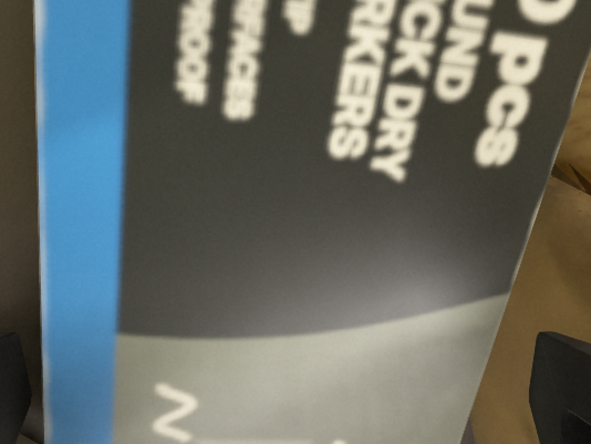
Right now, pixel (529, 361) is 65 millimeters from the gripper tips.
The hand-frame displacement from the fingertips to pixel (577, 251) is 51 millimeters right, 19 millimeters up and 6 millimeters forward.
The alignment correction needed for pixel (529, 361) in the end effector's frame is 55 millimeters right and 19 millimeters down.
